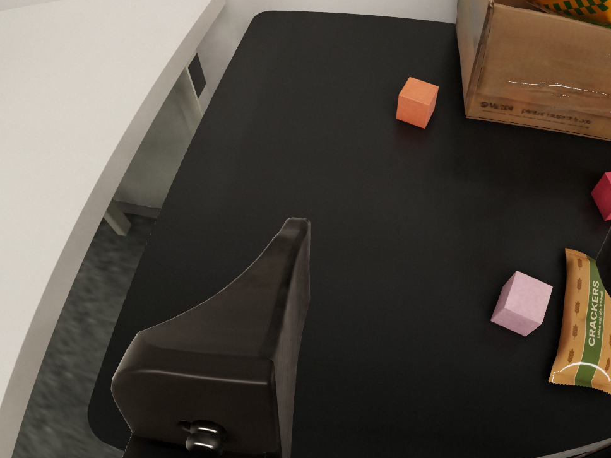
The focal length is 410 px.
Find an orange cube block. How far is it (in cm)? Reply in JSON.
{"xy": [415, 99], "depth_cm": 41.3}
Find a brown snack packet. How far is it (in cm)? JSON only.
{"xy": [587, 354], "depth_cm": 25.0}
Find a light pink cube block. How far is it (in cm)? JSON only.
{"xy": [517, 295], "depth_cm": 27.7}
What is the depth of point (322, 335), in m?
0.31
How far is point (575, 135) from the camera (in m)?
0.41
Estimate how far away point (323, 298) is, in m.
0.33
